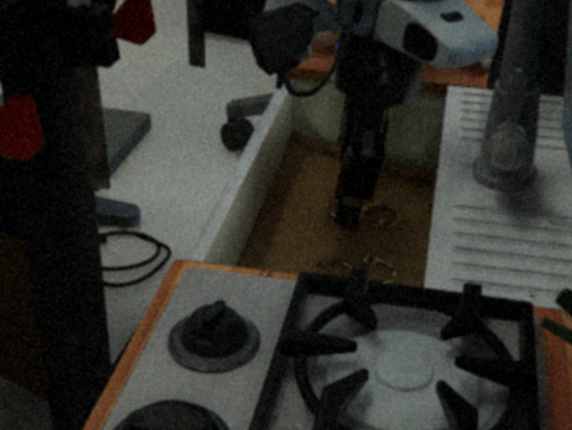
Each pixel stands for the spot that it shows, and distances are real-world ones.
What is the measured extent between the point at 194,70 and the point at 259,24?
1671mm

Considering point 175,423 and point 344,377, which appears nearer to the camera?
point 175,423

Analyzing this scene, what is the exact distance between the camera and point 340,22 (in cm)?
68.8

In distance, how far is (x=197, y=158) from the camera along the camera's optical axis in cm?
189.2

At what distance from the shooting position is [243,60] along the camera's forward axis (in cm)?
235.5

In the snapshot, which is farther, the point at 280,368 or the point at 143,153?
the point at 143,153

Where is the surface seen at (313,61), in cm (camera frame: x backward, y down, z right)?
(-86.4, -15.0, 2.7)

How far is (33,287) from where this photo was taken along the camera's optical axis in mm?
1014

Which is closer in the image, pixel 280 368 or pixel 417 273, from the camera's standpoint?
pixel 280 368

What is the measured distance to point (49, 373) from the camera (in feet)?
3.552

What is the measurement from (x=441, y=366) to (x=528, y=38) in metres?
0.264

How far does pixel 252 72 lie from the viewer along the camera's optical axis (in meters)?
2.287

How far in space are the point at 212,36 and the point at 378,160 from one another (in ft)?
6.144

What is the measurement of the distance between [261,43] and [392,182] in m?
0.279

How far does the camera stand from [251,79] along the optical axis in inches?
88.57

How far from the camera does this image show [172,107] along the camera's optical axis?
2.100 m

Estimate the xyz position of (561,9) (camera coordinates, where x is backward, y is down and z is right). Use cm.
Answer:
(-77.0, -18.2, 24.3)
